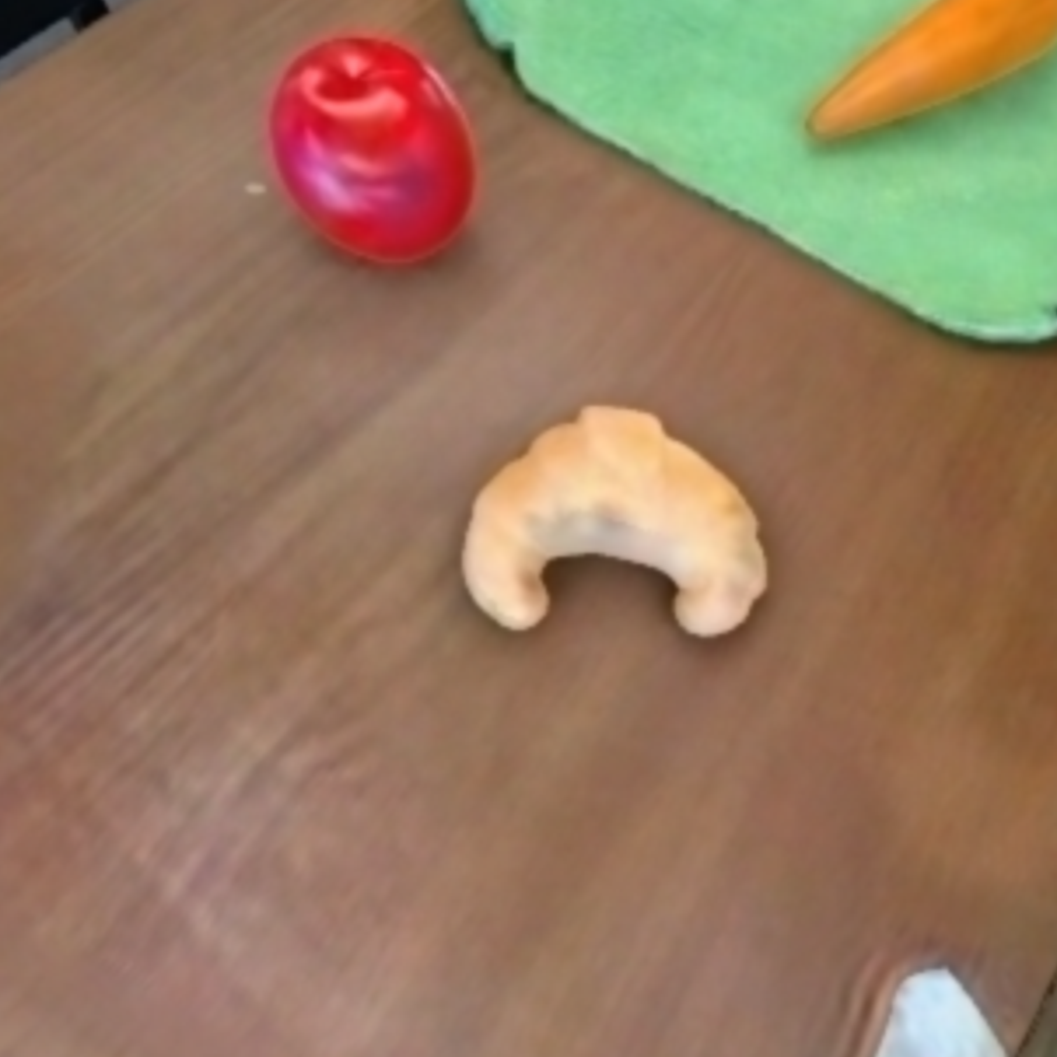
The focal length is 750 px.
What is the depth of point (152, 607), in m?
0.161
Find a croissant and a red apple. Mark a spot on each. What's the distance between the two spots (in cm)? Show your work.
Croissant: pixel (512, 530), depth: about 15.5 cm
Red apple: pixel (383, 113), depth: about 15.5 cm
Offset across the image: about 9.0 cm
Depth offset = 15.5 - 15.5 = 0.0 cm
Total distance = sqrt(offset across the image^2 + depth offset^2) = sqrt(9.0^2 + 0.0^2) = 9.0 cm
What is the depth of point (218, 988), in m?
0.139
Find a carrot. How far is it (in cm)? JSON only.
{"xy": [971, 33], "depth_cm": 20.5}
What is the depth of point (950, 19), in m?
0.204
